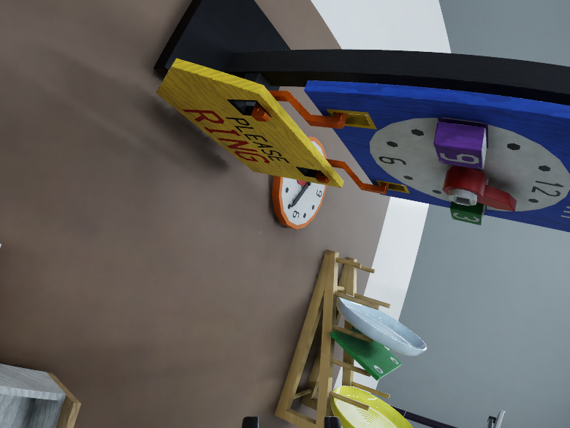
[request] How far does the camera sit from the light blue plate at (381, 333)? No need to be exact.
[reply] 55 centimetres
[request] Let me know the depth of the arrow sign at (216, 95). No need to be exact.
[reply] 25 centimetres
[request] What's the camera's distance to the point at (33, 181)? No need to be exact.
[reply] 24 centimetres
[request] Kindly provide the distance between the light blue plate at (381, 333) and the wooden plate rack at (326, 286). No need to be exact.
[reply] 13 centimetres
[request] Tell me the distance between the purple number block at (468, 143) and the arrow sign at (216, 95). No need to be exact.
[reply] 16 centimetres
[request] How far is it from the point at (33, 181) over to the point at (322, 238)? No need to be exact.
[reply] 48 centimetres
